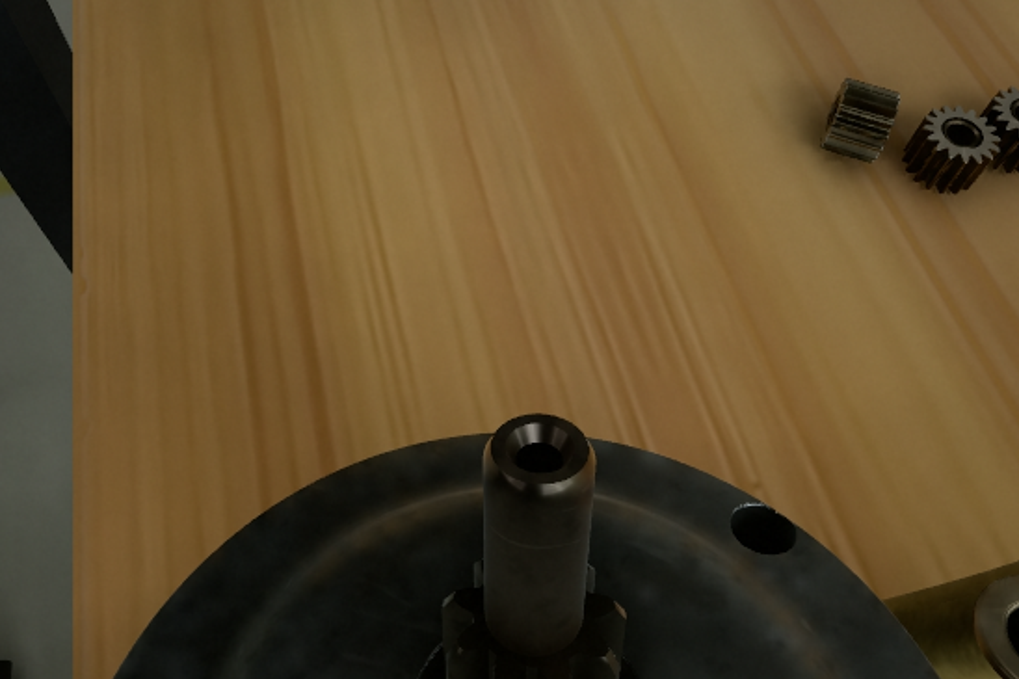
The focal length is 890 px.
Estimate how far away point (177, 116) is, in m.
0.23
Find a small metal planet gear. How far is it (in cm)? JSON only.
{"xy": [958, 164], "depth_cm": 21.4}
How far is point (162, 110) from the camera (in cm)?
23.0
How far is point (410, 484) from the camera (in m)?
0.09
